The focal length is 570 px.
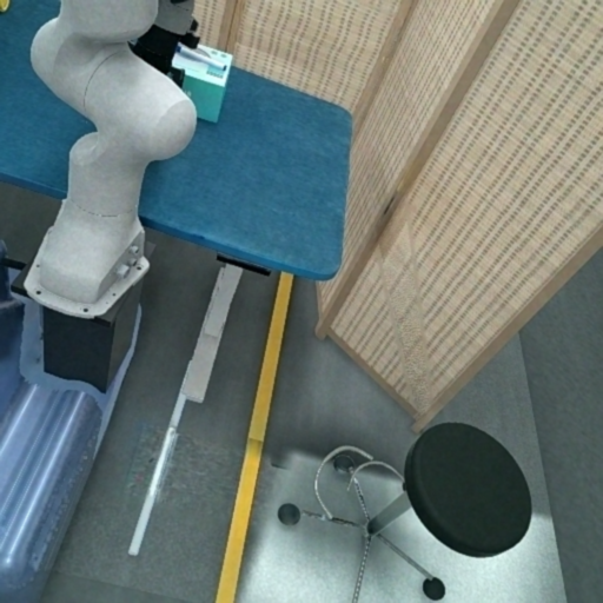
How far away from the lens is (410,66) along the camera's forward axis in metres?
1.648

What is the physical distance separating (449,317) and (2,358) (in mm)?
1161

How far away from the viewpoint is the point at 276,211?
1.281 metres

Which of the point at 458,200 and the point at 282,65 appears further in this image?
the point at 282,65

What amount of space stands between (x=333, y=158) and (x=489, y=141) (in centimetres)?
38.7

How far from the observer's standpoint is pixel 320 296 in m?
2.104

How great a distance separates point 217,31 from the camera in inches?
72.25

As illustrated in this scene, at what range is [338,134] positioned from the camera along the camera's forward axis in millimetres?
1571

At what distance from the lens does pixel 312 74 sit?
190.0cm

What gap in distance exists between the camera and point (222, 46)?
186.8 centimetres

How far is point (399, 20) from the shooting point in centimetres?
173.8

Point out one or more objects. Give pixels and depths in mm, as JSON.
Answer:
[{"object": "stool", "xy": [472, 521], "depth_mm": 1200}]

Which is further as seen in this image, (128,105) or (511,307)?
(511,307)

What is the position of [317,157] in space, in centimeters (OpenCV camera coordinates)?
(4.1, -37.2, 146.9)

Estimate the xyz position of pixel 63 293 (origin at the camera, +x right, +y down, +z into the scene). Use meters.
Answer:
(-0.389, -0.013, 0.929)

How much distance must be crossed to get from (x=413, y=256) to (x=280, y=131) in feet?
1.711

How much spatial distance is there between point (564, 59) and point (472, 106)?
0.734ft

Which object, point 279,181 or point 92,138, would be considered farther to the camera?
point 279,181
